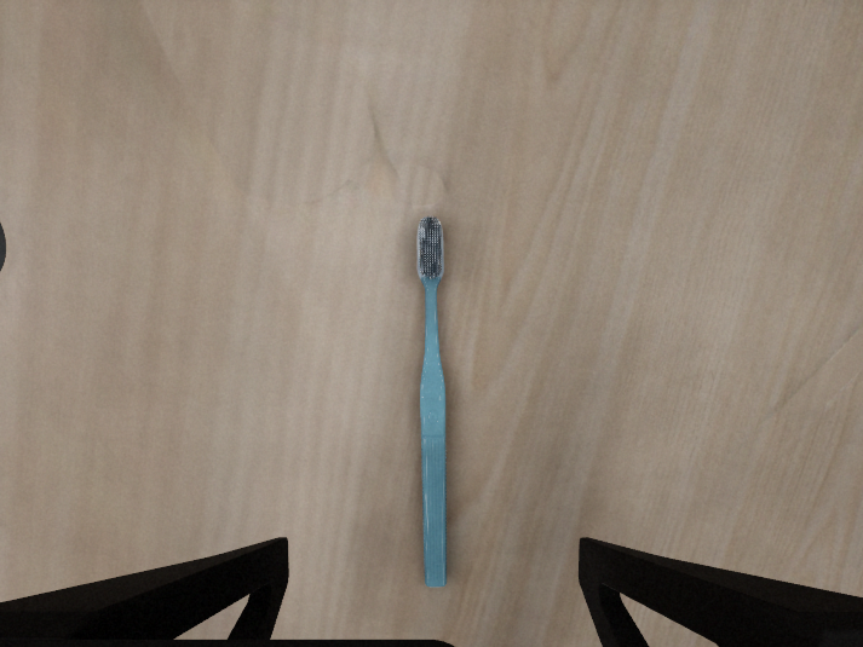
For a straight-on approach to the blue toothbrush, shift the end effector 0.2 cm to the right and 2.3 cm up.
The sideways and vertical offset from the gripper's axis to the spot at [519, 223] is 4.2 cm to the right and 11.8 cm up.
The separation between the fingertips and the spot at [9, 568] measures 24.8 cm.
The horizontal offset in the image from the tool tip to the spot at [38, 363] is 19.4 cm to the left.
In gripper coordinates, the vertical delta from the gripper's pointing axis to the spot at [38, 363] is 5.2 cm up.
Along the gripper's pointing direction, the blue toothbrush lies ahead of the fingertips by 7.3 cm.
